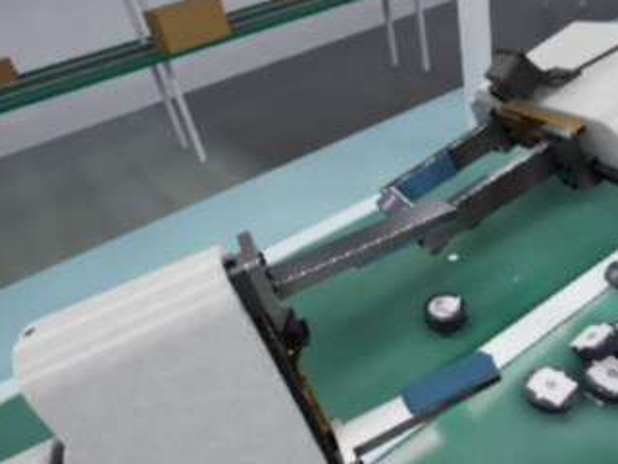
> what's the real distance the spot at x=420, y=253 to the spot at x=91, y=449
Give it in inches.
24.9 in
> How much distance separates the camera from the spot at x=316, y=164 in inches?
45.8 in
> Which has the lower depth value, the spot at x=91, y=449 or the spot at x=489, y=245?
the spot at x=91, y=449
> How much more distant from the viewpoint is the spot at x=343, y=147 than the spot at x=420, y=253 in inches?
16.6 in
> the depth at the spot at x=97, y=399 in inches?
8.3 in
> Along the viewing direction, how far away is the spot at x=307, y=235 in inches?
35.7 in
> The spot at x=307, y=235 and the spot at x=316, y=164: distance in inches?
11.9 in
